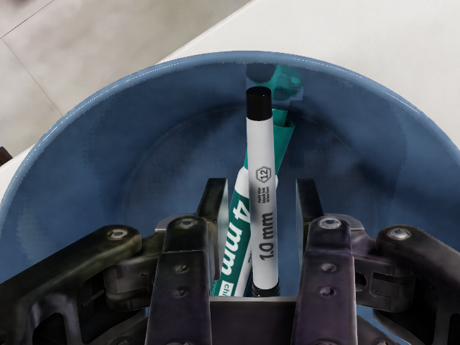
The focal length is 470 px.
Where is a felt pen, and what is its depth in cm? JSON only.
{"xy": [265, 186], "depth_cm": 17.6}
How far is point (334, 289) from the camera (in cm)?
9.7
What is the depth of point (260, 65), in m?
0.140
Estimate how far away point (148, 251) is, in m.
0.131
